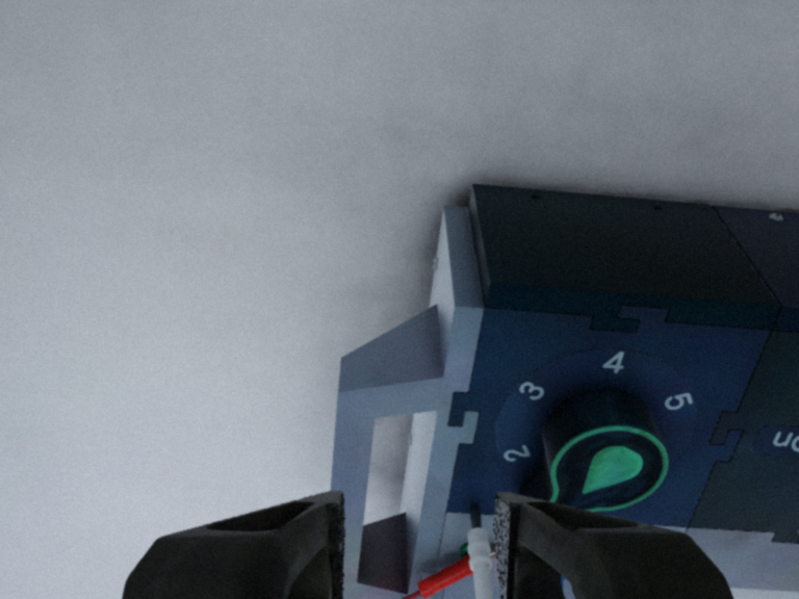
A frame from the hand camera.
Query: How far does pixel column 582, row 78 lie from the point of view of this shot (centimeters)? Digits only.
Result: 31.9
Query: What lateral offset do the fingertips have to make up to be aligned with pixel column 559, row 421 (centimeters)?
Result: 5.2 right
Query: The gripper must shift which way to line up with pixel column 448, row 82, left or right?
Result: right
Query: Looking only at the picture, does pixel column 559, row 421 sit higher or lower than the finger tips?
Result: higher
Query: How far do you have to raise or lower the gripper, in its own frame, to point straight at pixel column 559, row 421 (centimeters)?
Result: 1.8 down
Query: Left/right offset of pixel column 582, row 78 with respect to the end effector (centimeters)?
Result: 6.5 right
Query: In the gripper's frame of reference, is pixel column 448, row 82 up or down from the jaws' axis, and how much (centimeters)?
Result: 10.0 up
